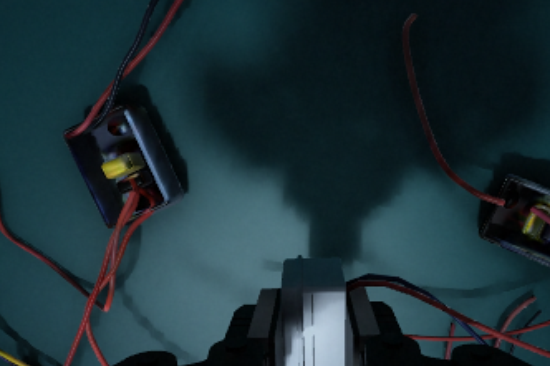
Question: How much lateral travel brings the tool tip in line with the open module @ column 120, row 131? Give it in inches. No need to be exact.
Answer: Left 3 inches

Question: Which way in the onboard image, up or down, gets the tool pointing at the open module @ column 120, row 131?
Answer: Up

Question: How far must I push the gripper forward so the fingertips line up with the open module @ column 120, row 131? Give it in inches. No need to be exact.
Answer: Around 2 inches

